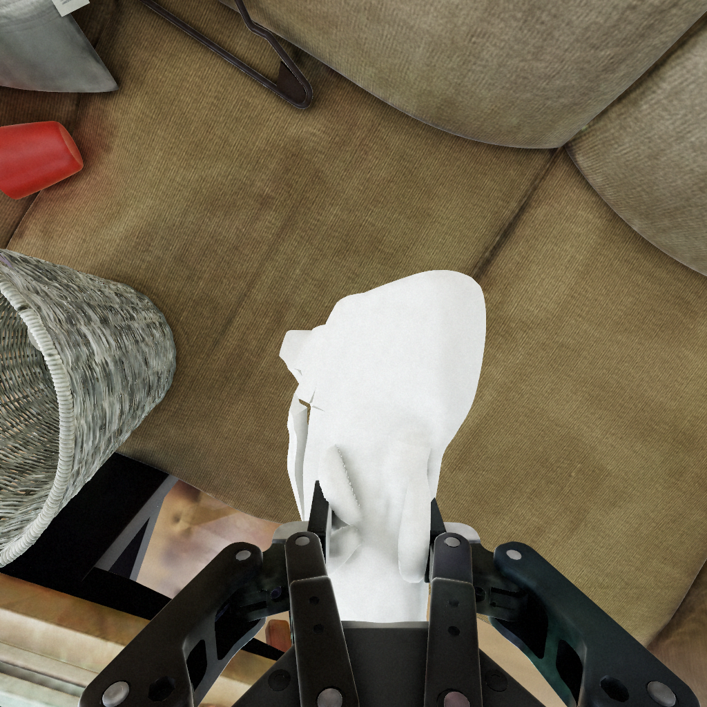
My fingers vs the grey wicker basket seen at (121, 369): how far apart, left to right, in millimetres? Answer in JSON. Count right as positive.
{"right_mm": -225}
remaining gripper advance to the grey wicker basket seen at (121, 369), in millimetres? Answer in JSON.
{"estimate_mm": 221}
